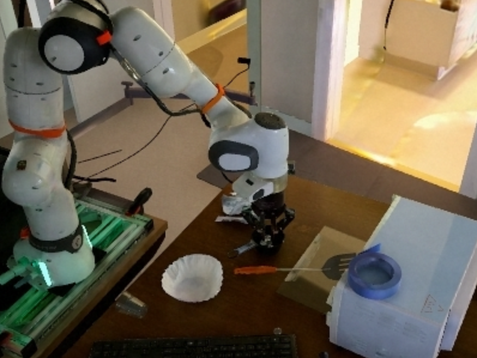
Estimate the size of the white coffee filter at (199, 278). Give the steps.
Real size ≈ 14.4 cm
Endpoints: (163, 278), (222, 278)
Size in the image = 222 − 163 = 59 px
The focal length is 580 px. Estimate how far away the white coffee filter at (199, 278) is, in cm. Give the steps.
Depth = focal length × real size / size in the image = 580 × 14.4 / 59 = 141.6 cm
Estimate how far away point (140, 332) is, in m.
1.33
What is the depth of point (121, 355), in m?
1.26
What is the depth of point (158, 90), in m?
1.15
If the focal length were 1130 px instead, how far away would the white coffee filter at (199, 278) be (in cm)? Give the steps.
Depth = focal length × real size / size in the image = 1130 × 14.4 / 59 = 275.8 cm
